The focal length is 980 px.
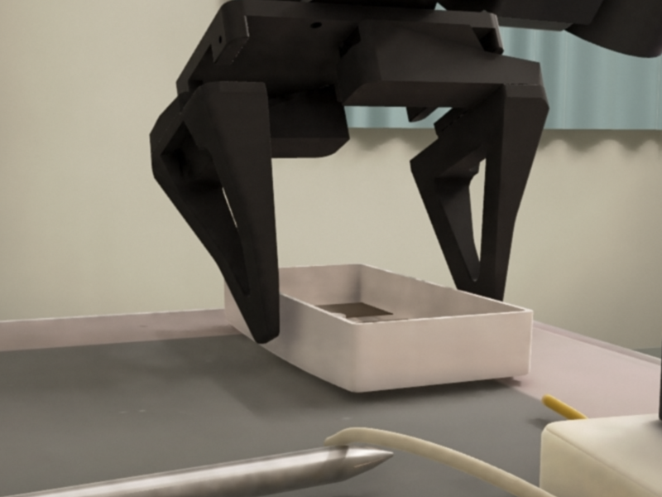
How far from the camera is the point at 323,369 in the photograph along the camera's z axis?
11.33 inches

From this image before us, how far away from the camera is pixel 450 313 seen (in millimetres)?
332

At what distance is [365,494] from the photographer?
20.0cm

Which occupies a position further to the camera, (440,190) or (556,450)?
(440,190)

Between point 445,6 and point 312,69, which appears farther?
point 445,6

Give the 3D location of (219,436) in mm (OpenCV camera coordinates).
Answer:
(-27, 46, 237)

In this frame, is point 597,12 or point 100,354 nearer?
point 100,354

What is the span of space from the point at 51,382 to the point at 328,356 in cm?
8.2

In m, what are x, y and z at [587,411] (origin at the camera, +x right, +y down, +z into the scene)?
(0.068, 0.043, 0.264)

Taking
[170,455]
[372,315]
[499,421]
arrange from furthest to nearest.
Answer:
[372,315], [499,421], [170,455]

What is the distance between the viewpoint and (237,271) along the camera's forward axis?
31.8 centimetres

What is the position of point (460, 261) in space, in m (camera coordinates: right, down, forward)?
(0.047, 0.005, 0.356)

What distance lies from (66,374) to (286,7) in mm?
133

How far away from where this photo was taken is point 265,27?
31.2cm

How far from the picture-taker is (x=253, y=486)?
17.8cm

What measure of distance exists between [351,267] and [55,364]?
0.132 meters

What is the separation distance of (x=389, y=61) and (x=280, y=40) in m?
0.036

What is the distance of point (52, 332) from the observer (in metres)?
0.360

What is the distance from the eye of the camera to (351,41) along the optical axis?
326 mm

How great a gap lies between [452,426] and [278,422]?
0.044m

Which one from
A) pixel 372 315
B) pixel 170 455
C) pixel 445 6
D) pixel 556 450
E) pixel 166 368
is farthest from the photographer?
pixel 445 6

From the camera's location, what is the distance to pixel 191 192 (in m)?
0.333

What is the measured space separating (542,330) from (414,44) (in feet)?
0.401
